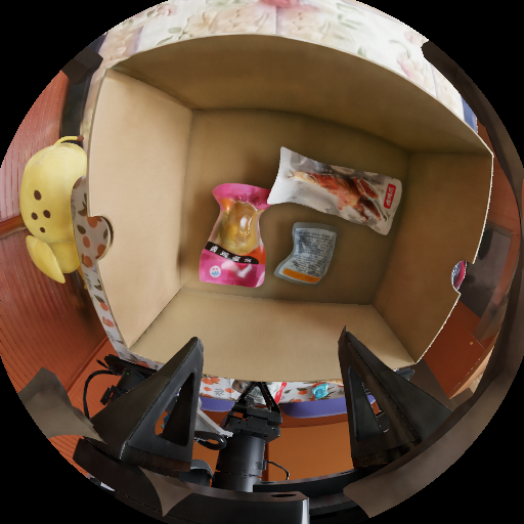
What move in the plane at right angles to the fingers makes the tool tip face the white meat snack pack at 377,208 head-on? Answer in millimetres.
Just 127 mm right and 46 mm up.

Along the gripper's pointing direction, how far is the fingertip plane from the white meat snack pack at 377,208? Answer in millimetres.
About 139 mm, forward only.

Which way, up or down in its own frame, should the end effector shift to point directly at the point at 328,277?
It's down in the gripper's frame.

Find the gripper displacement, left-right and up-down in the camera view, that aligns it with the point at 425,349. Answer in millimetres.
Slide 172 mm right and 65 mm down.

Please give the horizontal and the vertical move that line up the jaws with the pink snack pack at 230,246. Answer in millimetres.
Adjust 40 mm left and 3 mm up.

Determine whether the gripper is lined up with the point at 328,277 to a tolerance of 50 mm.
nope

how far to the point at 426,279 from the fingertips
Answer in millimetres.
Close to 189 mm.

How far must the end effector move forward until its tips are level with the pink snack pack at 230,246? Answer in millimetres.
116 mm along the approach axis.

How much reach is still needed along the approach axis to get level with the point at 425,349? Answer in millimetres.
I'd say 16 mm.

